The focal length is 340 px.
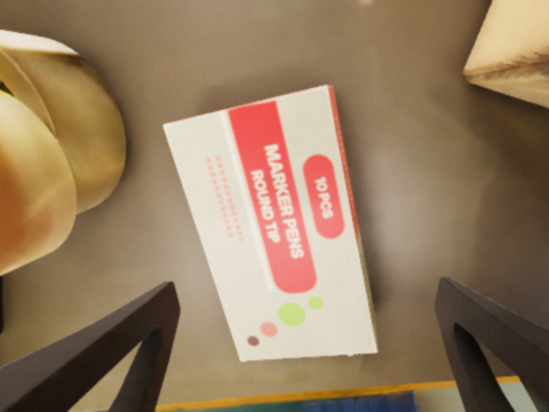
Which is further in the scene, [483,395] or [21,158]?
[21,158]

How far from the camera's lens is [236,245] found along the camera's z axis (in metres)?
0.174

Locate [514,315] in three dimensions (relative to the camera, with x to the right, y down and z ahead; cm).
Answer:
(5.8, 2.6, 7.8)

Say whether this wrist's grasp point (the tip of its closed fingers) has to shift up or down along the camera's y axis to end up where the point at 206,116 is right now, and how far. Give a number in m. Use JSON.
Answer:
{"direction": "up", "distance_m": 0.071}

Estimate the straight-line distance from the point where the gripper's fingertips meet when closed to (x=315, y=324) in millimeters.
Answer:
71

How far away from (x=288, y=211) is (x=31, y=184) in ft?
0.351

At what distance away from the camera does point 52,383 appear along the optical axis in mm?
66

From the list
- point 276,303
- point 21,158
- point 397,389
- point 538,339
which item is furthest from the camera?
point 397,389

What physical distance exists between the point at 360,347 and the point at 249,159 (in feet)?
0.373

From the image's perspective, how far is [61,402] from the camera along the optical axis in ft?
0.222

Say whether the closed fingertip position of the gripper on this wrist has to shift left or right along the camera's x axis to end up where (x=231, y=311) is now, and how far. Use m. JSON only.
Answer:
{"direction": "left", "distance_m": 0.034}

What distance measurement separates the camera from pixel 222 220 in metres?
0.171

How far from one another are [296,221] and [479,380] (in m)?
0.095

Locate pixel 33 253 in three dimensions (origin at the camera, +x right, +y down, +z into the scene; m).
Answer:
(-0.107, 0.021, 0.161)

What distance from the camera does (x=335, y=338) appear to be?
179mm

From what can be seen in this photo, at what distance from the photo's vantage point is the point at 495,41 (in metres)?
0.123

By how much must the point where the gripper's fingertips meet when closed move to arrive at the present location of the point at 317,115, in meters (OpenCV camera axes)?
(0.008, -0.069, 0.028)

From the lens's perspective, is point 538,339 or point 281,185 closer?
point 538,339

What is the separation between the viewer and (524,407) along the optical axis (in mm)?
1058

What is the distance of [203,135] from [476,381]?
139 mm

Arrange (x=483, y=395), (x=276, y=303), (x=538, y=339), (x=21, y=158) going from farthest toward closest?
(x=276, y=303) → (x=21, y=158) → (x=483, y=395) → (x=538, y=339)

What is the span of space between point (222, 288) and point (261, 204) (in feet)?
0.179

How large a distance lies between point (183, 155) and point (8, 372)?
0.112m

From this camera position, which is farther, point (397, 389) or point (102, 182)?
point (397, 389)

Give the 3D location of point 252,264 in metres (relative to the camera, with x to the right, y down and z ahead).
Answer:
(-0.011, 0.030, 0.176)

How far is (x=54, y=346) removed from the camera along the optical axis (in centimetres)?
7.6

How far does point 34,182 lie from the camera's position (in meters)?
0.146
